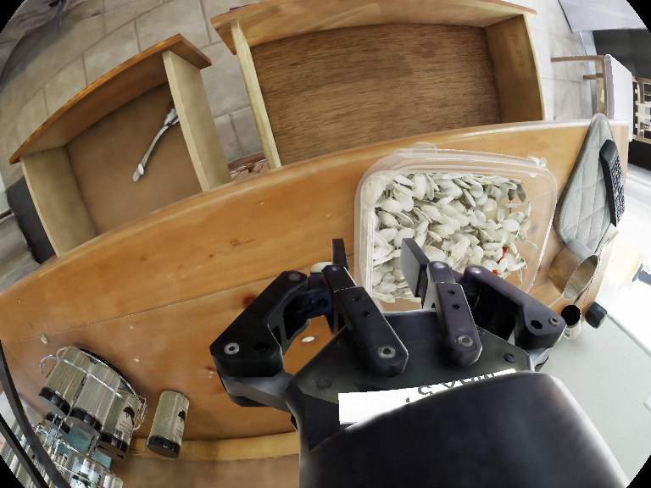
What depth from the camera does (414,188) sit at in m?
0.185

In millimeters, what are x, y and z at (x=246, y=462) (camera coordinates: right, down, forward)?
(-130, 357, 321)

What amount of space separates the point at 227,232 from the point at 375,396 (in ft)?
0.613

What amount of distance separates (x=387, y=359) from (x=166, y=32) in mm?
1274

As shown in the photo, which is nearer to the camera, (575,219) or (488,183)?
(488,183)

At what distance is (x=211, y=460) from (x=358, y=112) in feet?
2.141

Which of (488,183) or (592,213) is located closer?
(488,183)

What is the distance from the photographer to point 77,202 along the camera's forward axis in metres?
0.367

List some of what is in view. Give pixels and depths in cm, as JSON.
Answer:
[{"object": "gray pot holder", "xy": [585, 203], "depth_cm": 25.1}, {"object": "largest metal measuring cup", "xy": [572, 261], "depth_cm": 25.6}, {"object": "spice jar", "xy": [168, 418], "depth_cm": 25.0}, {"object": "black remote", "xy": [612, 167], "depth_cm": 21.3}]

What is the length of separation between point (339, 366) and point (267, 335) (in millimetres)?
26

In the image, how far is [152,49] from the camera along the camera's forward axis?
0.696ft

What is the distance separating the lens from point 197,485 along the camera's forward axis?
0.920 feet

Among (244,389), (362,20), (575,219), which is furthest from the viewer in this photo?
(362,20)

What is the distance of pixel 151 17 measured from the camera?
25.55 inches

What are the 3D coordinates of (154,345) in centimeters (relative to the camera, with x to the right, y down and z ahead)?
(-20.1, 11.9, 25.4)

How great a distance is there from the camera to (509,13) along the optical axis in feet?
0.863

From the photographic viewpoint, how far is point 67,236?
0.328 meters

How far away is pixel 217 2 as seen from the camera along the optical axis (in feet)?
2.256
